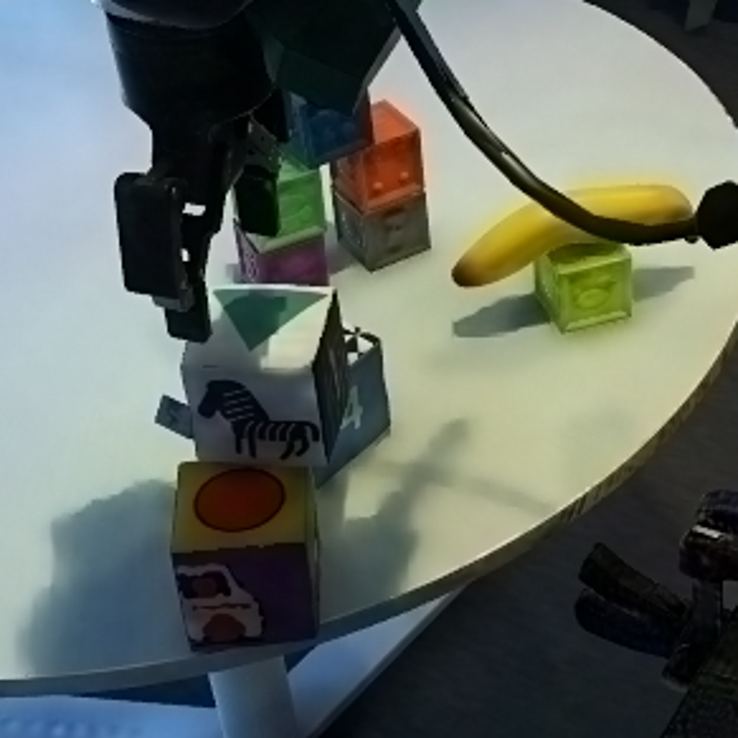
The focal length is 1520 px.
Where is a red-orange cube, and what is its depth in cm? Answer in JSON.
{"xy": [356, 178], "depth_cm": 111.9}
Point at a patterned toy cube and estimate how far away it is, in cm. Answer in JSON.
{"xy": [272, 404], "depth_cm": 84.2}
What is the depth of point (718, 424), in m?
2.062
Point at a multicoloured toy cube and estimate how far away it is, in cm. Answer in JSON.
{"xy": [259, 543], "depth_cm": 83.3}
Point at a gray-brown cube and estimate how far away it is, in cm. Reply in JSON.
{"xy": [371, 232], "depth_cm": 113.5}
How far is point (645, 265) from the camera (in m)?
1.125
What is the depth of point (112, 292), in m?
1.174
